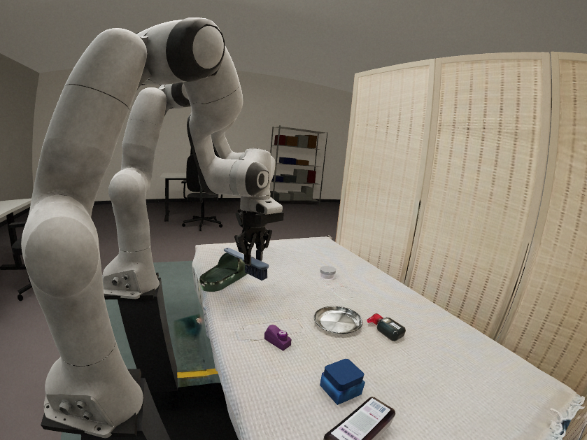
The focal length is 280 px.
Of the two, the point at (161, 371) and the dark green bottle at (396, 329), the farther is the point at (161, 371).
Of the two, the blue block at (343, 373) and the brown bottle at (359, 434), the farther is the blue block.
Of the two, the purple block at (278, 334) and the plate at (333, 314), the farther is the plate.
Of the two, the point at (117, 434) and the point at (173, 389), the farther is the point at (173, 389).
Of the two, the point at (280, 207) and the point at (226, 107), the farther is the point at (280, 207).
